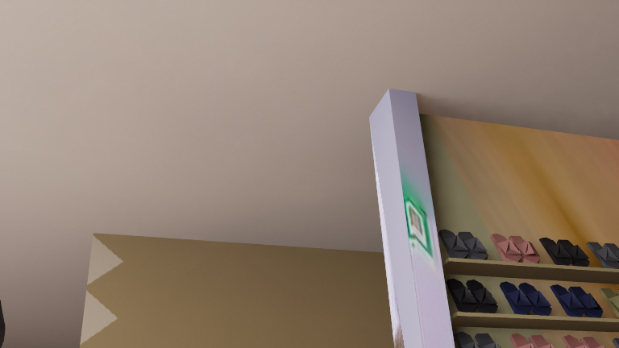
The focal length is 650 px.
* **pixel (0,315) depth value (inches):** 3.6
